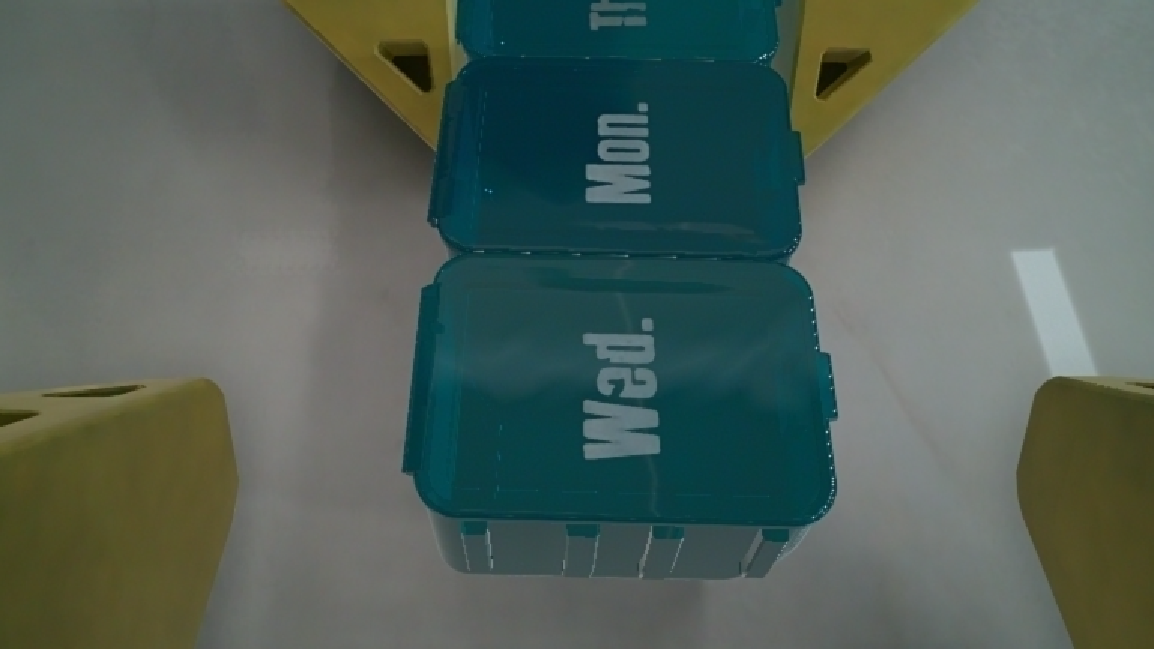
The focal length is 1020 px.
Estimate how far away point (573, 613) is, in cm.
11.6
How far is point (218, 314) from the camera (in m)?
0.135
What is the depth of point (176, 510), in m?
0.089
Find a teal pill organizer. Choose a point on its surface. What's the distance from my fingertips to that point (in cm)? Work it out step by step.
Where the fingertips would meet: pixel (636, 423), depth ≈ 10.5 cm
Teal pill organizer: pixel (586, 140), depth ≈ 11.4 cm
Forward = object depth - fingertip depth = 11.4 - 10.5 = 0.9 cm
Right of the fingertips ≈ -0.5 cm
Down from the fingertips ≈ -3.1 cm
Straight-line distance = √(forward² + right² + down²) = √(0.9² + (-0.5)² + (-3.1)²) = 3.3 cm
